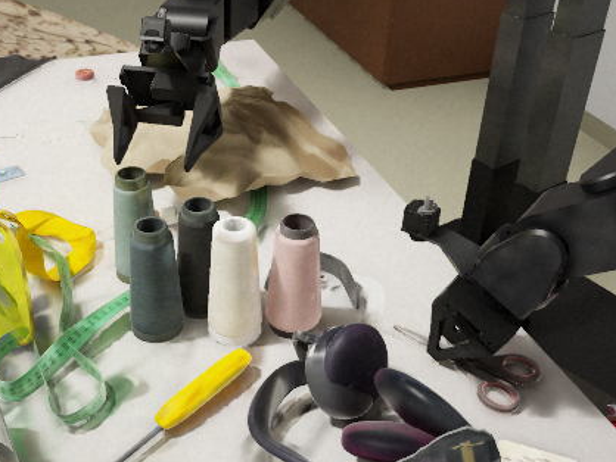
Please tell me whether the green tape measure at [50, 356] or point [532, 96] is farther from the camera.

point [532, 96]

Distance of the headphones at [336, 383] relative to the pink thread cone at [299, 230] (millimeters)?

155 mm

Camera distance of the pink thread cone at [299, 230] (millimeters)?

740 mm

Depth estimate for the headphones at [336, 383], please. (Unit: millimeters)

655 mm

